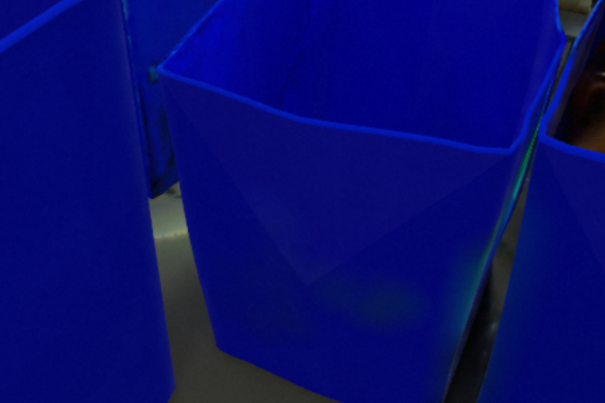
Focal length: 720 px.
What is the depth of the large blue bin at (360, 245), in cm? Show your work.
Physical span: about 61.2 cm
Edge pixels: (163, 101), (515, 207)
Span in pixels = sqrt((515 - 163)^2 + (207 - 101)^2) = 368 px
Depth = focal length * physical span / span in pixels = 720 * 61.2 / 368 = 119.7 cm
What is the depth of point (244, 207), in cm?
127.9
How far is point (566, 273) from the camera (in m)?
1.140
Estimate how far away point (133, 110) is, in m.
1.141
